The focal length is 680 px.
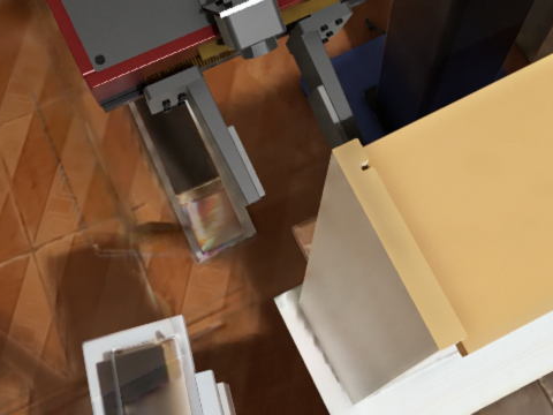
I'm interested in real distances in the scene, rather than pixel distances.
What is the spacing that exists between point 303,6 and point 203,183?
799mm

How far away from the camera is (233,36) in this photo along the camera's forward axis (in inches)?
11.23

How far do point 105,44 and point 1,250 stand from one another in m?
1.30

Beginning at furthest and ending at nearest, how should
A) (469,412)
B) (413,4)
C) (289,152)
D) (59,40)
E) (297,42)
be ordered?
1. (59,40)
2. (289,152)
3. (413,4)
4. (469,412)
5. (297,42)

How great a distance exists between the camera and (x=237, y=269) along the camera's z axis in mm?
1438

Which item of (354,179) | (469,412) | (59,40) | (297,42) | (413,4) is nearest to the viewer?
(354,179)

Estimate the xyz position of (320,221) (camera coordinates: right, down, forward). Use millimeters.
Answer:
(24, 8, 361)

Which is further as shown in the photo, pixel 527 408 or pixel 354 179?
pixel 527 408

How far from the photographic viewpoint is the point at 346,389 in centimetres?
56.2

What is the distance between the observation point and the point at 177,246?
4.796 ft

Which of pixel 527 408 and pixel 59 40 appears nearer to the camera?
pixel 527 408

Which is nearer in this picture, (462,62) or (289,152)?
(462,62)

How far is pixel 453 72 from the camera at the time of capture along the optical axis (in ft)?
3.69

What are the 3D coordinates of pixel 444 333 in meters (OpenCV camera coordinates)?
(0.063, 0.047, 0.255)

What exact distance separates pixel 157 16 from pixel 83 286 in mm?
1221

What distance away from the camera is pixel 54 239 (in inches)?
58.43

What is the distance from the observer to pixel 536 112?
0.926ft

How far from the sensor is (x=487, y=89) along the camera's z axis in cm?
28.7

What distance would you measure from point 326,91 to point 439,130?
2.56 inches

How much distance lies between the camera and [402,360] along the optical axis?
319 millimetres

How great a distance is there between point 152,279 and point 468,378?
3.184ft

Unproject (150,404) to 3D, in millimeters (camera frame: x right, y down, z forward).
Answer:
(-144, 224, 783)

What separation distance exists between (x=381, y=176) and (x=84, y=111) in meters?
1.39
